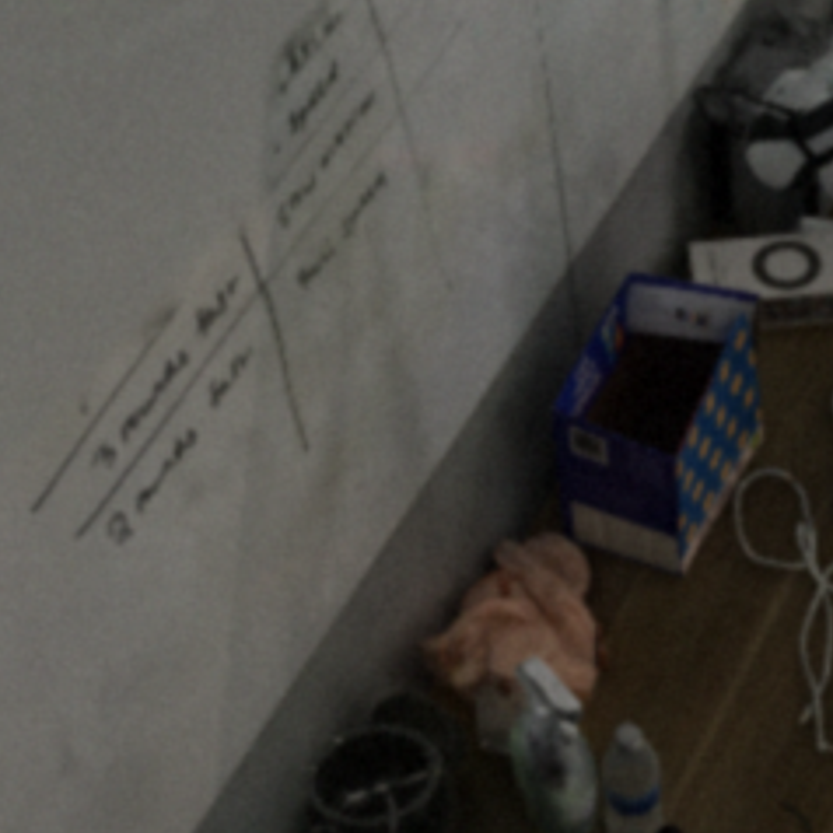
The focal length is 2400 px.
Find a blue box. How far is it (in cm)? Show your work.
Position in the image: (652, 439)
Opposite edges: (613, 556), (703, 283)
Span in pixels = √((703 − 613)² + (556 − 283)²) = 287 px
Physical span ≈ 34.1 cm
Distance = focal length × physical span ÷ span in pixels = 2400 × 34.1 ÷ 287 = 285.2 cm
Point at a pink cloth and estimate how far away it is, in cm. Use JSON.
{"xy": [495, 628], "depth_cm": 267.4}
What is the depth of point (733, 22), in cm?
320.2
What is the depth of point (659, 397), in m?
3.01
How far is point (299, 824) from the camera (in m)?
2.61
